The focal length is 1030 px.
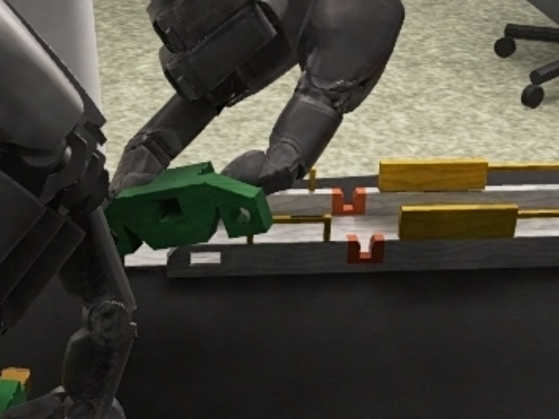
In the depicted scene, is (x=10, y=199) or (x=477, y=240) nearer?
(x=10, y=199)

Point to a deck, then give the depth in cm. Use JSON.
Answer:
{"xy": [403, 233], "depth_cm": 49.9}

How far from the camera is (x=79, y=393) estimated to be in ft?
1.074

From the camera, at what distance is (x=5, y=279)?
10.99 inches

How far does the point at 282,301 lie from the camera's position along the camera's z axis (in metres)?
0.482

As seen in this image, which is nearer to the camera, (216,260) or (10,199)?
(10,199)

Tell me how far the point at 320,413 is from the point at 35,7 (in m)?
0.426

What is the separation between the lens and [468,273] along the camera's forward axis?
510 mm

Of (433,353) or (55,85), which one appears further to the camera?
(433,353)

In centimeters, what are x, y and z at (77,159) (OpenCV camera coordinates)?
(-5.2, -1.3, 26.9)

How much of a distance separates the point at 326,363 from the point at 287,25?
5.82 inches

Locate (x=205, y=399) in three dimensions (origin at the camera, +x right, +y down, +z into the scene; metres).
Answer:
(-0.030, 0.076, 0.417)

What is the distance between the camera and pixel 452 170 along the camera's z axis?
21.42 inches

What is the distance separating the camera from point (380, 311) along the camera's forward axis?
478mm

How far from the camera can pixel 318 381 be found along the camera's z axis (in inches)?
16.90

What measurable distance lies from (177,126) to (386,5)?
0.104m

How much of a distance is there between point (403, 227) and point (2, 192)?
272 mm

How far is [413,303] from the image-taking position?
0.484 m
